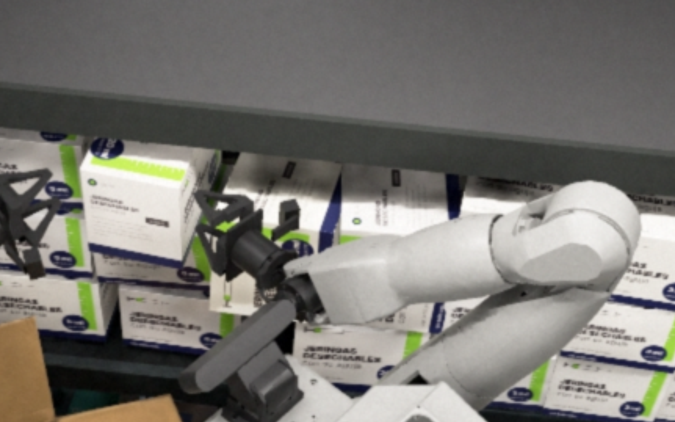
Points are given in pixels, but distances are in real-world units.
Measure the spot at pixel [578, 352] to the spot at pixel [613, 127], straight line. around 0.43 m
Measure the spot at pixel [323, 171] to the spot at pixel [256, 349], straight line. around 0.50 m
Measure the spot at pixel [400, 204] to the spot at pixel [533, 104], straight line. around 0.27 m
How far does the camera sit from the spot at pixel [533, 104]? around 2.11 m
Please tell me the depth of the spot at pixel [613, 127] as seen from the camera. around 2.08 m
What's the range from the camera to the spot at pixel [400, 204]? around 2.25 m
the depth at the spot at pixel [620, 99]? around 2.12 m
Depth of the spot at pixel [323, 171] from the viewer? around 2.30 m
